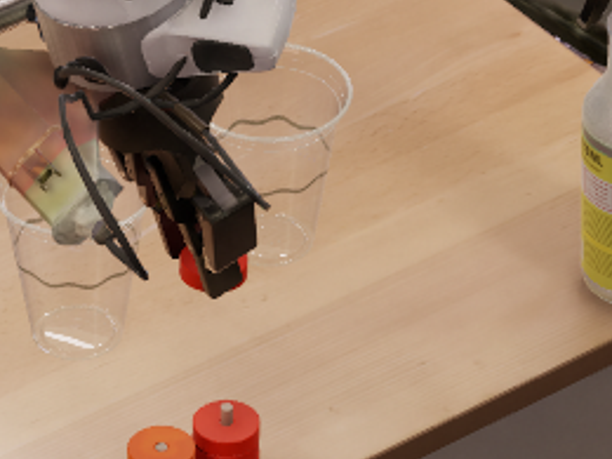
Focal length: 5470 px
Query: What is the distance between the red disc at pixel (205, 436) and pixel (31, 373), measured point to point in meters?
Result: 0.16 meters
Query: What is the distance between the camera and the red disc at pixel (205, 436) in meters?
Result: 2.95 meters
Query: How far is pixel (526, 328) from where the picture was taken in meters?
Result: 3.11 meters
Query: Depth estimate for pixel (326, 229), please. Answer in meters.
Result: 3.18 meters
Query: Work out how far pixel (163, 354) is from pixel (8, 257). Answer in meters.
Result: 0.13 meters
